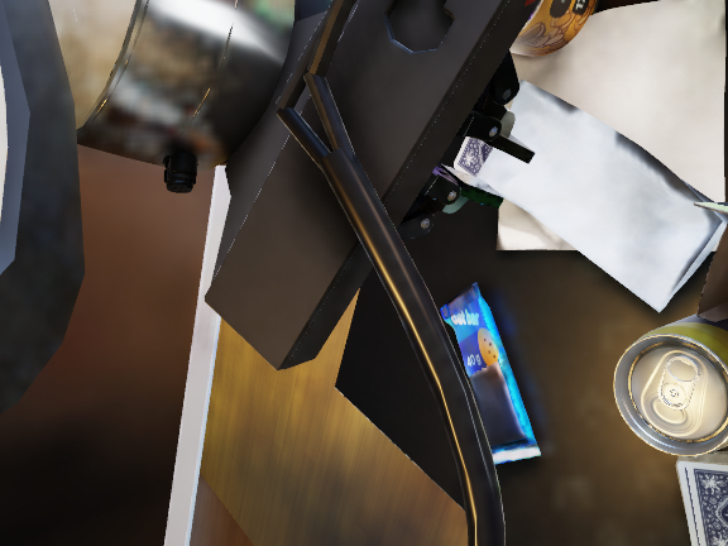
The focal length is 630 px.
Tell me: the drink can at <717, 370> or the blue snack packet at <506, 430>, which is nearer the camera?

drink can

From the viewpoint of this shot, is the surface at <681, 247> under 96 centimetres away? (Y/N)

Y.

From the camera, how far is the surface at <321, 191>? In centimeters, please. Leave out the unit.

17.5

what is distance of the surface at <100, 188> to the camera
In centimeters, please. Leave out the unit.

195.2

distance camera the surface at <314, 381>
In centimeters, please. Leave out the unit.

201.2

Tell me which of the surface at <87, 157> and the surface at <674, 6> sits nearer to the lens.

surface at <674, 6>

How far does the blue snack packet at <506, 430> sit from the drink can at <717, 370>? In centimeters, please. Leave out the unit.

26.2

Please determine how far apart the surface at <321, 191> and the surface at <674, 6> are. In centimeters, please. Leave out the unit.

32.9

